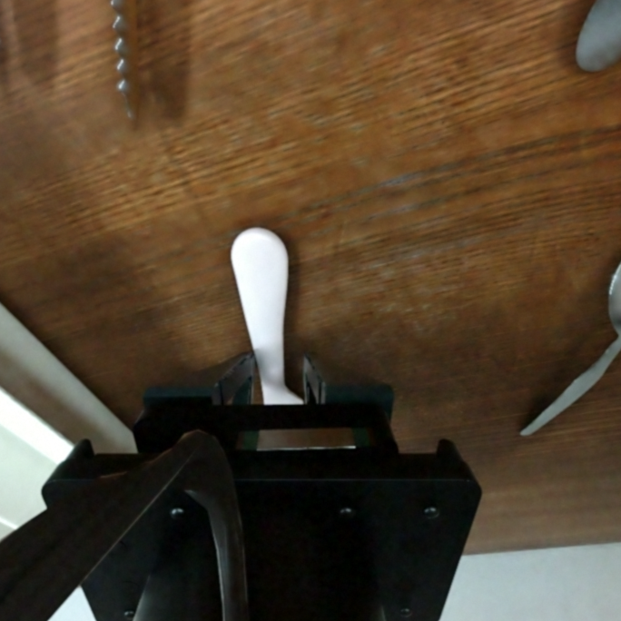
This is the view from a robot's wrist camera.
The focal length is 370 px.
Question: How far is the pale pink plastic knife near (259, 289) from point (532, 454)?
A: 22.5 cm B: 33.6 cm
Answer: A

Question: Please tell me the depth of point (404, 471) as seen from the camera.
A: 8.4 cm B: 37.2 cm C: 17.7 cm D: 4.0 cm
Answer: A

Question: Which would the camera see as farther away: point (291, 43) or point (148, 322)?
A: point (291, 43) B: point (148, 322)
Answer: B

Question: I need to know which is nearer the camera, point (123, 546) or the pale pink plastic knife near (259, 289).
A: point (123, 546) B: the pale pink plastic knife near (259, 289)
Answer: A

